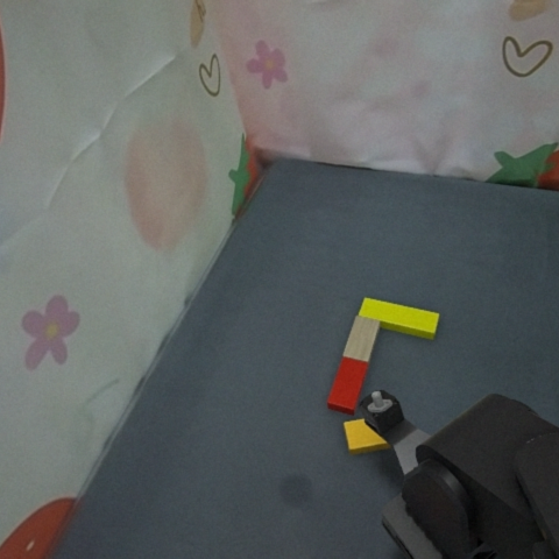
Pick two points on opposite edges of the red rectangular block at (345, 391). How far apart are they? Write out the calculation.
True size: about 6.3 cm
Edges: (339, 412), (355, 359)
Size in pixels = sqrt((355 - 339)^2 + (412 - 359)^2) = 55 px
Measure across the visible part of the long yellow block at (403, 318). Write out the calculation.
True size: about 9.1 cm
Edges: (361, 309), (436, 326)
Size in pixels = sqrt((436 - 361)^2 + (326 - 309)^2) = 77 px
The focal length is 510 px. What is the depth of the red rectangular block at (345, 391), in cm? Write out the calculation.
Distance from the camera = focal length * true size / size in pixels = 510 * 6.3 / 55 = 58.4 cm
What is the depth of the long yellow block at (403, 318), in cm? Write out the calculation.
Distance from the camera = focal length * true size / size in pixels = 510 * 9.1 / 77 = 60.3 cm
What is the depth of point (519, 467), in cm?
25.0
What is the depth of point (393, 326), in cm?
61.9
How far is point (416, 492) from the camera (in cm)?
32.5
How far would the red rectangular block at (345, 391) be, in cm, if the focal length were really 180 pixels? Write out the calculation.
Distance from the camera = focal length * true size / size in pixels = 180 * 6.3 / 55 = 20.6 cm
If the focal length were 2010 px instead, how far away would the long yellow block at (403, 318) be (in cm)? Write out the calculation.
Distance from the camera = focal length * true size / size in pixels = 2010 * 9.1 / 77 = 237.5 cm
